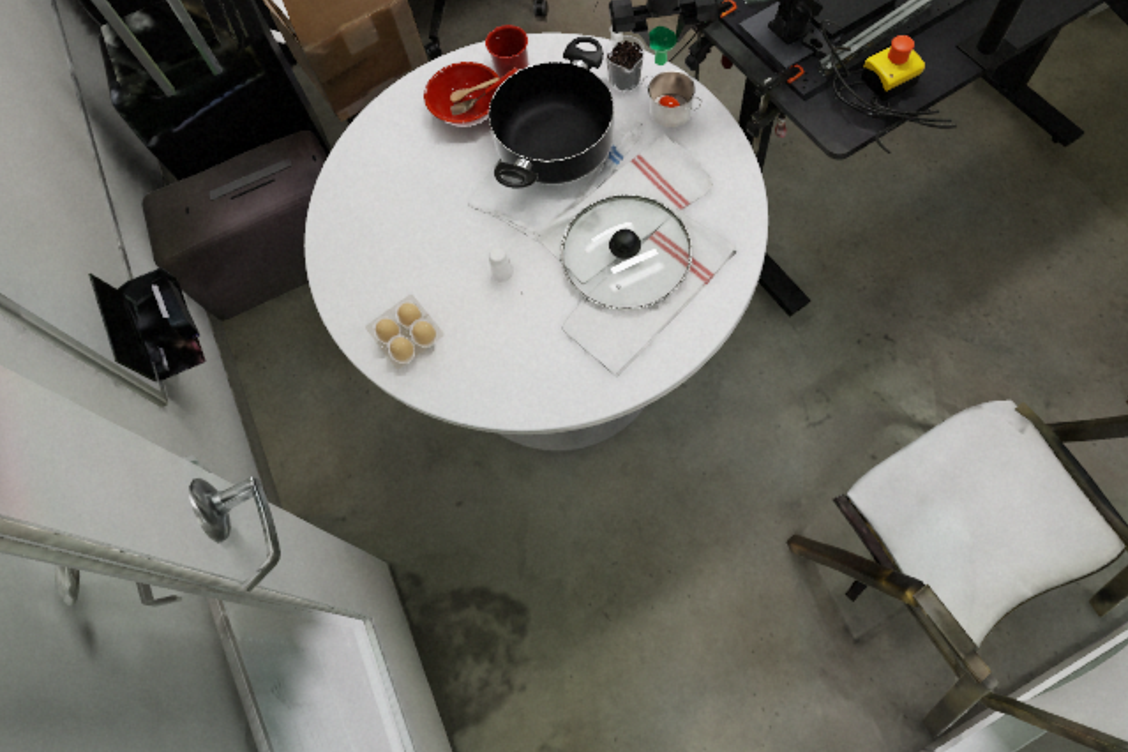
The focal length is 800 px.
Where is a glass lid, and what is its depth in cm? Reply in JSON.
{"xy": [634, 240], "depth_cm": 143.7}
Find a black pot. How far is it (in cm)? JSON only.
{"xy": [571, 117], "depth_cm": 164.8}
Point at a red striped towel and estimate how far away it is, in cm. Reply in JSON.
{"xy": [661, 163], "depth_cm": 157.7}
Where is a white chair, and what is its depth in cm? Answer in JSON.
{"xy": [996, 495], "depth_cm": 156.6}
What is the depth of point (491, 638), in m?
1.865
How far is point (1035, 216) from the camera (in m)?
2.241
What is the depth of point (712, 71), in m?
2.567
